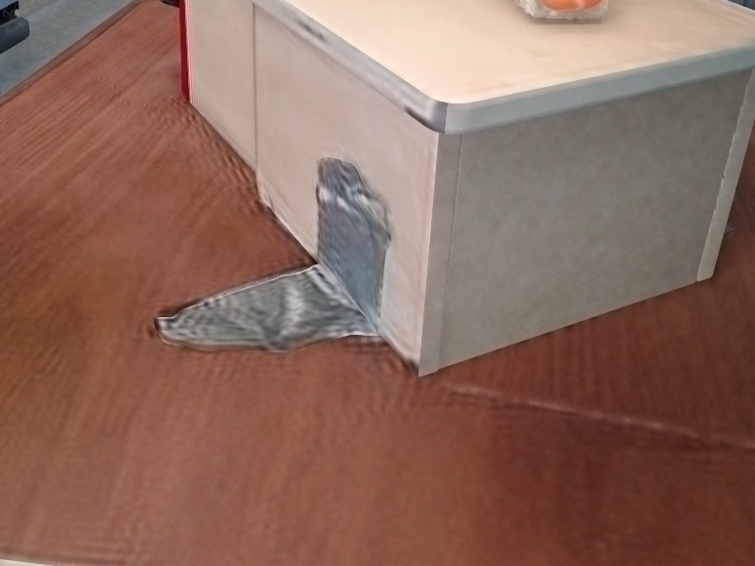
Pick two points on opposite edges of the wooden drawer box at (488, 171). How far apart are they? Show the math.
Actual span ≈ 18.3 cm
Edges: (254, 120), (726, 223)
Span in pixels = √((726 − 254)² + (223 − 120)²) = 483 px
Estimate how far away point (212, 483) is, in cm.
26.1
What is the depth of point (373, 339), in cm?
32.0
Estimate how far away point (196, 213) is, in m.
0.388
